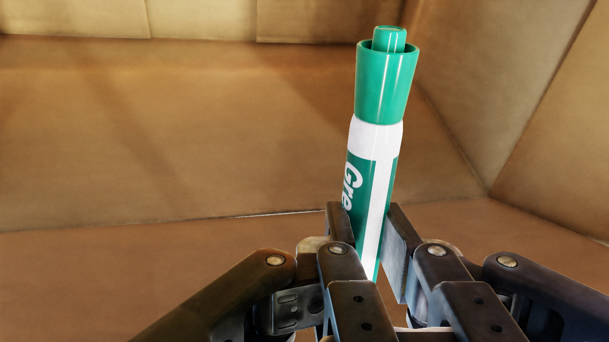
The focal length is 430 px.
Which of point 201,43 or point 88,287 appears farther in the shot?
point 201,43

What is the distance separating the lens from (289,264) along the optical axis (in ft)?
0.380

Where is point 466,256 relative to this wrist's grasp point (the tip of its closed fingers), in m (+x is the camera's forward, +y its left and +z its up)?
(0.075, -0.071, -0.028)

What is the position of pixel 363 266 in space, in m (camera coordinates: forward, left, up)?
(0.164, -0.023, -0.037)

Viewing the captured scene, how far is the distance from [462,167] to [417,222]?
0.106 meters

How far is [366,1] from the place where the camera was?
0.487m

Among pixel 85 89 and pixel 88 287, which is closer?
pixel 88 287

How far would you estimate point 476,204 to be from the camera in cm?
33.9

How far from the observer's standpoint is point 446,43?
0.413 meters

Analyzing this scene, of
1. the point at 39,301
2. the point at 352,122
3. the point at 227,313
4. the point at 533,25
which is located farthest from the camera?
the point at 533,25

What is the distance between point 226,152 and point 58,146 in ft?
0.440

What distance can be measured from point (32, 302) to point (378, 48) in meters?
0.201

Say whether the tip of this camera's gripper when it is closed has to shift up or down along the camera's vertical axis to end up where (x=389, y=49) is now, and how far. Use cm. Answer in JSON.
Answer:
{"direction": "up", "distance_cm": 5.7}

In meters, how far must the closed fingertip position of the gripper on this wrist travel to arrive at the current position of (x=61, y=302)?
0.151

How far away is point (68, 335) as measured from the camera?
184 millimetres

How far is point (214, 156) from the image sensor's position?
1.180 feet

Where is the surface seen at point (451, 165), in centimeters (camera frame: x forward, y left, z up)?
(38.2, -13.0, 0.5)

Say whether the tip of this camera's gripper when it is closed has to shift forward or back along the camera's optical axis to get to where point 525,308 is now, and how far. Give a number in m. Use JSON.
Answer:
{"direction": "back", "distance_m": 0.045}

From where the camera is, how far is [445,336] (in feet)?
0.309

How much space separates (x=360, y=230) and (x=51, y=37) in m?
0.436

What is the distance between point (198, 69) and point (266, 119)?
105 millimetres

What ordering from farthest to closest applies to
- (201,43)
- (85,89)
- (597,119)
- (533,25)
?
(201,43), (85,89), (533,25), (597,119)

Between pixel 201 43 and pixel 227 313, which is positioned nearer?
pixel 227 313

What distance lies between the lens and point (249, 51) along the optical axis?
0.482m

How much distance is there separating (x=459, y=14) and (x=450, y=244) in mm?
312

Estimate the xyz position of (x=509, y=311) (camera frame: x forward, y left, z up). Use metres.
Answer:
(0.118, -0.056, -0.038)

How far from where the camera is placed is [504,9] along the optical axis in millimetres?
331
